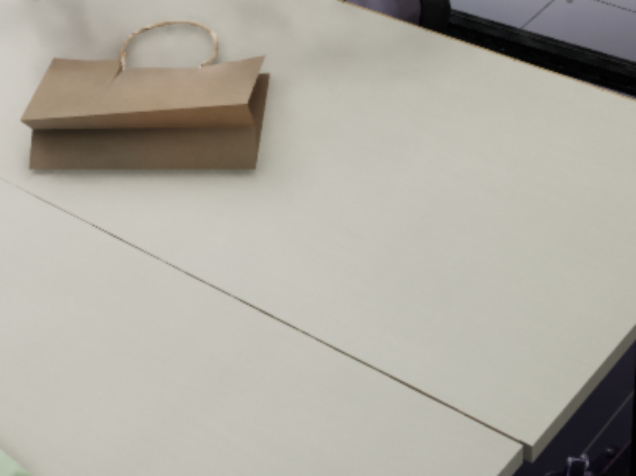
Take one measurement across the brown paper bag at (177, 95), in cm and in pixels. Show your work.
Physical size ≈ 22.0 cm
Endpoints: (32, 95), (266, 95)
Size in the image = 266 − 32 = 234 px
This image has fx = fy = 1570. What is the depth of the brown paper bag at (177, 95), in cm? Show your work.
Distance from the camera = focal length × physical size ÷ size in the image = 1570 × 22.0 ÷ 234 = 147.6 cm
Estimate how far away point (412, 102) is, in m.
1.452
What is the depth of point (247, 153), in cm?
139.4
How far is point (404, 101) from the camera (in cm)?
145.5
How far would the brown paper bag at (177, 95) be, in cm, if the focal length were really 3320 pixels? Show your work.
Distance from the camera = focal length × physical size ÷ size in the image = 3320 × 22.0 ÷ 234 = 312.1 cm
